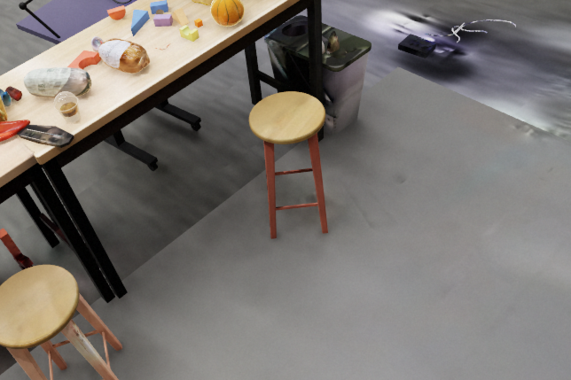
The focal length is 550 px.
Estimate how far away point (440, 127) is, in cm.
318.1
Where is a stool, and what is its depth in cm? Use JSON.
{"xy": [35, 318], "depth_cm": 188.6}
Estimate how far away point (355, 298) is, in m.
2.528
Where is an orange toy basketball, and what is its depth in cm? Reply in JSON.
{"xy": [224, 13], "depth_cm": 225.5}
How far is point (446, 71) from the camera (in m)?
3.504
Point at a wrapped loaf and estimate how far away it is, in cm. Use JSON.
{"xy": [79, 80], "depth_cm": 206.9}
